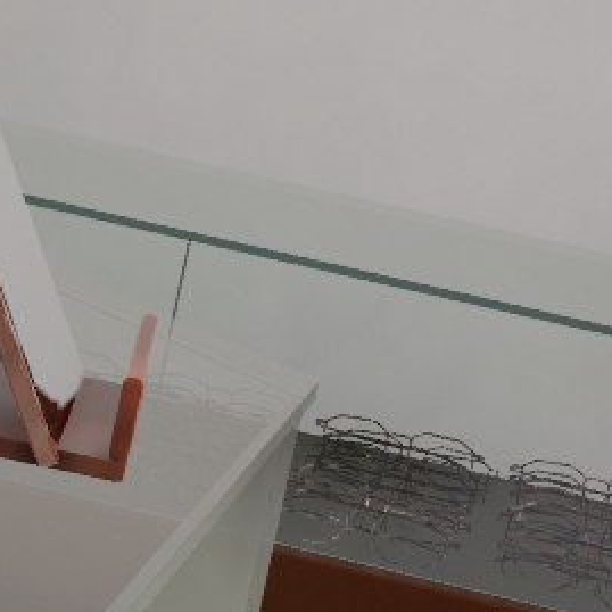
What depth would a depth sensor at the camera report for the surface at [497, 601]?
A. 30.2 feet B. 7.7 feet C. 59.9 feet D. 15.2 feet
B
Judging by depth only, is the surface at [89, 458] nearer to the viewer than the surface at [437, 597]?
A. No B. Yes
B
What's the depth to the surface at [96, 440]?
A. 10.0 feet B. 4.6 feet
B
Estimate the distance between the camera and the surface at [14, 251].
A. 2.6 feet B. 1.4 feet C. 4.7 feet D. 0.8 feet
C
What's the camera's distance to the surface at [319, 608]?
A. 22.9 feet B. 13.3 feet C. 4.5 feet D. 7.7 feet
D
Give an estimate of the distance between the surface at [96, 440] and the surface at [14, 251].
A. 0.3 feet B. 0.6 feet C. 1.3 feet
A
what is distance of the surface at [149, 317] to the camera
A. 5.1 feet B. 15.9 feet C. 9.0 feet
A
